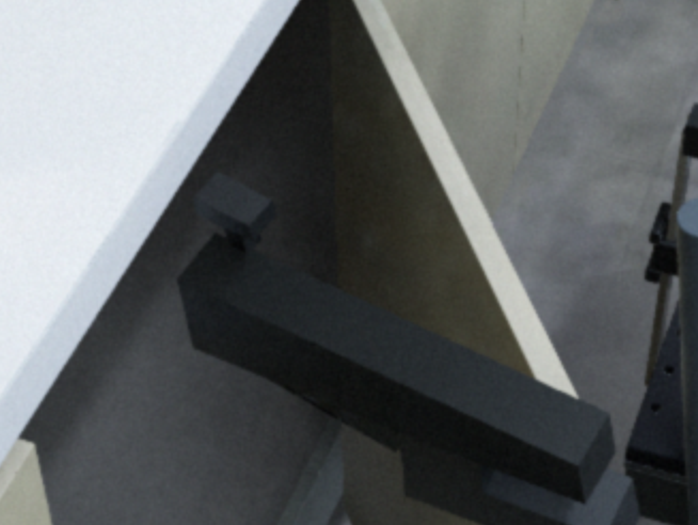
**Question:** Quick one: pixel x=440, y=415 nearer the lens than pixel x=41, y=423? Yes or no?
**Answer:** Yes

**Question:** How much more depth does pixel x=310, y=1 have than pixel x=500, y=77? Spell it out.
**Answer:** Fifty-eight centimetres

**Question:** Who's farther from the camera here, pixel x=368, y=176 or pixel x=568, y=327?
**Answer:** Pixel x=568, y=327

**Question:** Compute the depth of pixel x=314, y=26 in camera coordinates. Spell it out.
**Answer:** Two hundred forty-seven centimetres

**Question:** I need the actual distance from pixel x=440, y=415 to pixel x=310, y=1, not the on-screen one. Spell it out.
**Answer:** One hundred eighty-one centimetres

